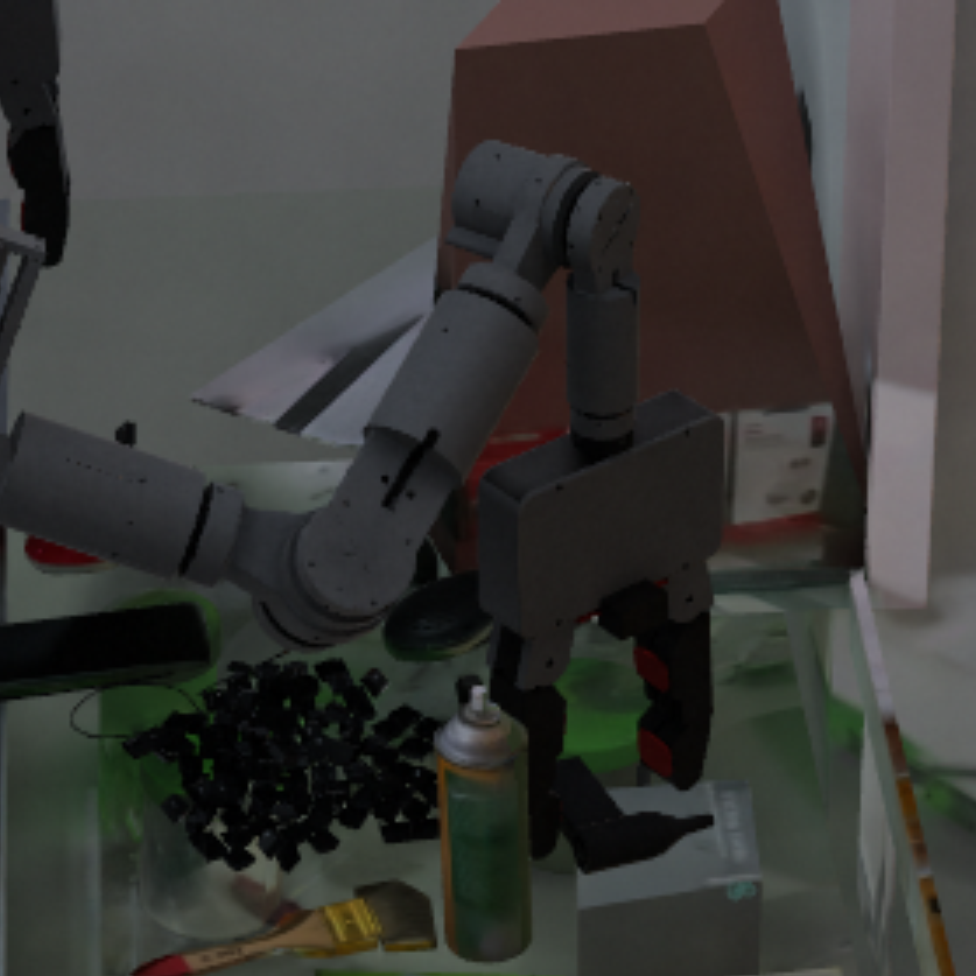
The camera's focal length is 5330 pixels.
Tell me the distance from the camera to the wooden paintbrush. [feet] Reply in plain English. The depth of the wooden paintbrush is 11.7 ft.
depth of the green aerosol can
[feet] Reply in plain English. The green aerosol can sits 11.4 ft from the camera.
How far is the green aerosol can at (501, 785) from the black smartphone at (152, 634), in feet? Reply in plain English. Between the green aerosol can at (501, 785) and the black smartphone at (152, 634), the distance is 1.5 ft.
